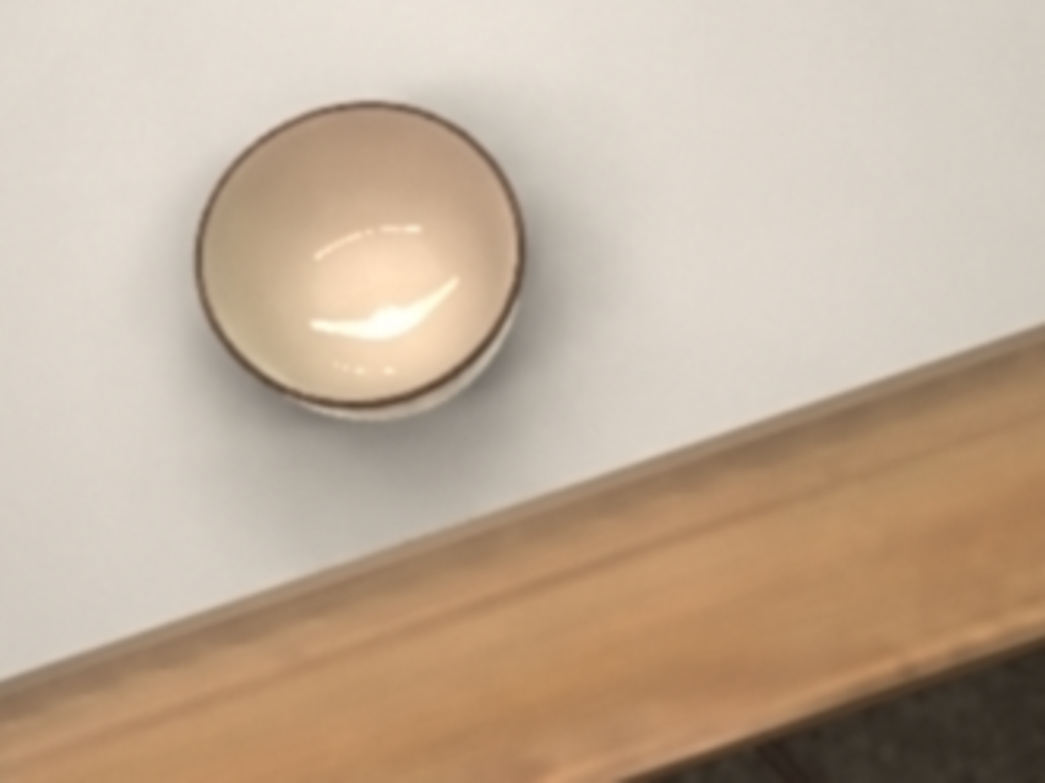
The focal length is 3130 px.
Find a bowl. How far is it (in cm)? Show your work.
Pixel: (329, 222)
Edges: (195, 260), (523, 260)
Size in the image = 523 - 195 = 328 px
True size ≈ 11.6 cm
Depth = focal length × true size / size in the image = 3130 × 11.6 / 328 = 110.7 cm
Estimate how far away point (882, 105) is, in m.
1.149
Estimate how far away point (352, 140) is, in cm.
113.6
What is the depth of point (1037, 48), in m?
1.146
